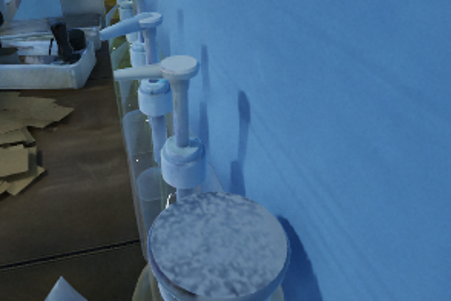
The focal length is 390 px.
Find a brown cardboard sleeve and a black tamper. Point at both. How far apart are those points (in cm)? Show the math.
Brown cardboard sleeve: at (14, 103), depth ~ 77.7 cm
Black tamper: at (59, 29), depth ~ 79.1 cm
Gap across the image ~ 17.4 cm
Depth gap = 79.1 - 77.7 = 1.4 cm
Straight-line distance = sqrt(gap across the image**2 + depth gap**2) = sqrt(17.4**2 + 1.4**2) = 17.5 cm
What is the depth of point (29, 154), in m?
0.645
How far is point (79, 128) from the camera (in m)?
0.717
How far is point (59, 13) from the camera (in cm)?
112.9
